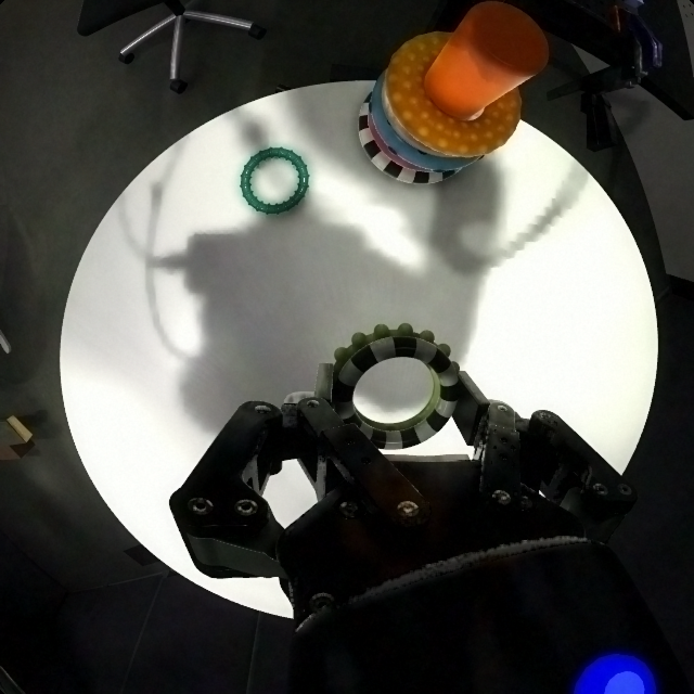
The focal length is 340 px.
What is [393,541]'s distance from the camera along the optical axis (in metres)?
0.068

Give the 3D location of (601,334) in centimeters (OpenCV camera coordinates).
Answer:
(31.4, -1.5, 33.2)

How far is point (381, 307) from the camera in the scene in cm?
31.6

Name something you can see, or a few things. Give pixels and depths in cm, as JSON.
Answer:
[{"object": "yellow ring", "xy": [408, 79], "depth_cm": 14.3}, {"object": "orange rod", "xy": [474, 79], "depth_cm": 10.7}, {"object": "dark green ring", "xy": [245, 180], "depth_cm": 26.0}, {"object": "striped ring", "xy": [445, 405], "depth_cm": 15.3}]

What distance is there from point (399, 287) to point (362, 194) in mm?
93

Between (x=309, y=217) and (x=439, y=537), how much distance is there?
27.5 centimetres

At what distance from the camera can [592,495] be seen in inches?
2.96

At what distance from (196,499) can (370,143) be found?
10.81 inches

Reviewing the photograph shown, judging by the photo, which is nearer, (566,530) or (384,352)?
(566,530)

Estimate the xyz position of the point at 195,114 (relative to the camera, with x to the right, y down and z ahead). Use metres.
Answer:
(-0.612, -0.941, 1.035)

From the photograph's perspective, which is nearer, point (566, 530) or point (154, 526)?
point (566, 530)

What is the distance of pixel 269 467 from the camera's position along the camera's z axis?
11.1 cm

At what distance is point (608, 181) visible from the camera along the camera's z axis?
3.729ft

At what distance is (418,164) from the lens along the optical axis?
21.1 centimetres

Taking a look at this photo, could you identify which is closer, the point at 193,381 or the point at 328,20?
the point at 193,381

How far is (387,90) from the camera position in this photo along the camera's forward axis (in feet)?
0.498

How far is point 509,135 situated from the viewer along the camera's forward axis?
157 millimetres

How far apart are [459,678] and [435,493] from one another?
2.43 inches
